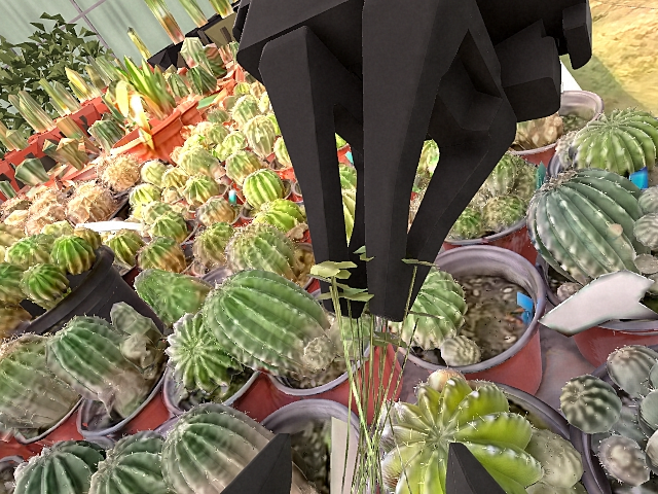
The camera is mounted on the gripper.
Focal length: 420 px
Work out which of the white label at x=606, y=294 and the clover weed at x=354, y=294 is closer to the camera. -> The clover weed
Work out which of pixel x=344, y=235 and pixel x=450, y=354 is closer to the camera. -> Pixel x=344, y=235
Work out which of pixel x=567, y=308 and pixel x=336, y=222 is closer to the camera. -> Pixel x=336, y=222
